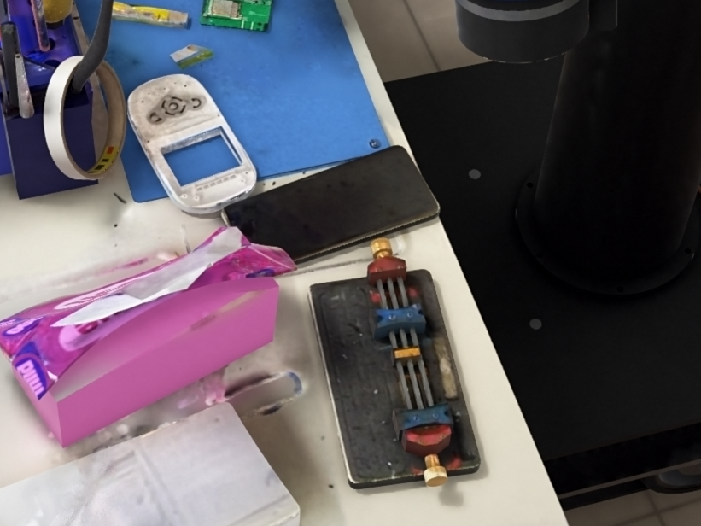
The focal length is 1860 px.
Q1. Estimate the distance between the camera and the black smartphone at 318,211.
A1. Approximately 1.40 m

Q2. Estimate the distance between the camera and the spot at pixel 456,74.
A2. Approximately 2.06 m

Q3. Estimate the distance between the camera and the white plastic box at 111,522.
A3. Approximately 1.22 m

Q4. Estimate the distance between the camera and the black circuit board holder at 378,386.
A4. Approximately 1.31 m

